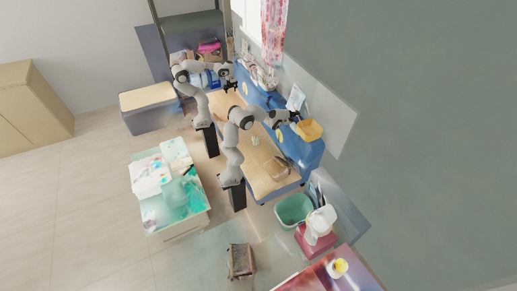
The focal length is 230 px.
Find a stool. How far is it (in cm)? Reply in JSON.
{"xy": [244, 256], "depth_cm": 192.9}
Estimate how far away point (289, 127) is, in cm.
219.6
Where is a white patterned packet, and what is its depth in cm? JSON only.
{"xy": [146, 170], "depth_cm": 203.6}
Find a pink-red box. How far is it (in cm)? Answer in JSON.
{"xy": [325, 245], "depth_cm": 197.2}
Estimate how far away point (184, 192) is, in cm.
193.0
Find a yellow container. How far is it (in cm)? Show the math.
Pixel: (315, 128)
Opposite edges: (301, 120), (317, 138)
Apparent size = √((317 − 301)² + (138 − 120)²) = 24 px
Physical size ≈ 22.1 cm
Distance from the camera = focal length × physical size / apparent size = 230 × 22.1 / 24 = 211.8 cm
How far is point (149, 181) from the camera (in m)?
1.952
